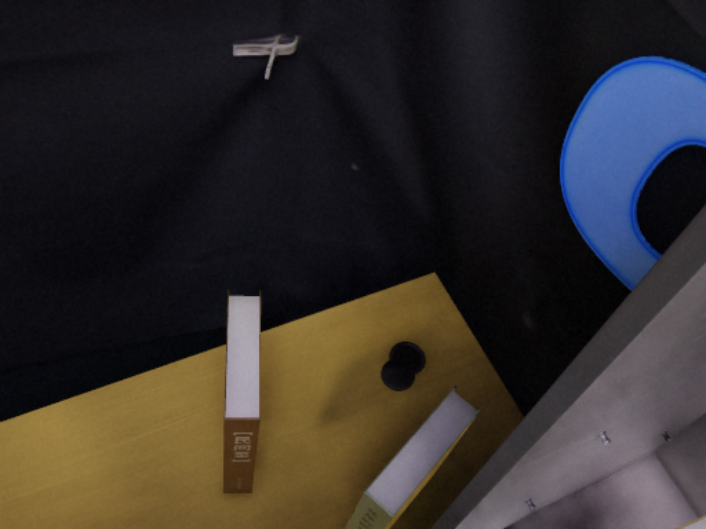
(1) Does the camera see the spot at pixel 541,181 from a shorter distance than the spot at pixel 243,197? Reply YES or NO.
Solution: YES
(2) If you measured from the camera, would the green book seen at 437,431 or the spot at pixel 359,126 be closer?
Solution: green book seen at 437,431
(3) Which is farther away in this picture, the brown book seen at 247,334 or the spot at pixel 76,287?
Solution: spot at pixel 76,287
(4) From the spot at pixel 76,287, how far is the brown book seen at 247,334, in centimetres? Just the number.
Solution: 94.9
